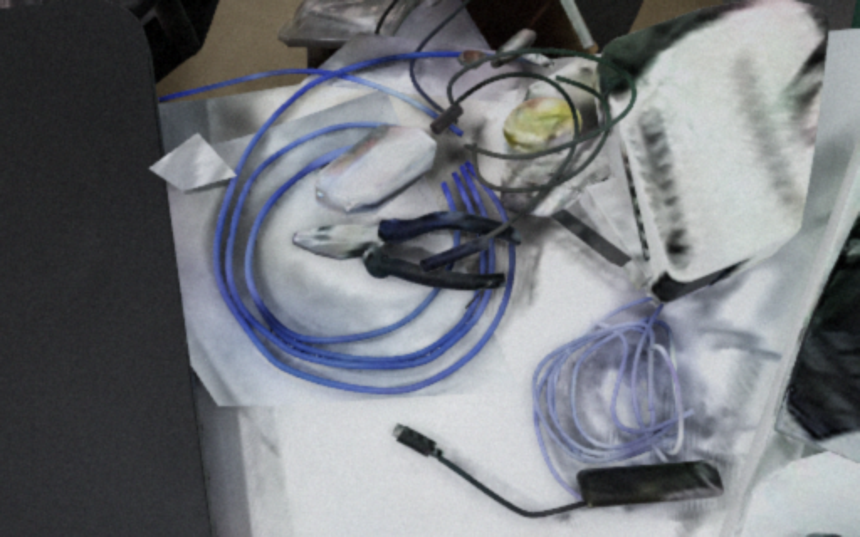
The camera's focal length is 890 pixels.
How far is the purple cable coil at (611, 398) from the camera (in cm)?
60.7
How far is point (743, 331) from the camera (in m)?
0.673
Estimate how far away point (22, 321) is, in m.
0.595
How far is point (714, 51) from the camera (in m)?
0.709
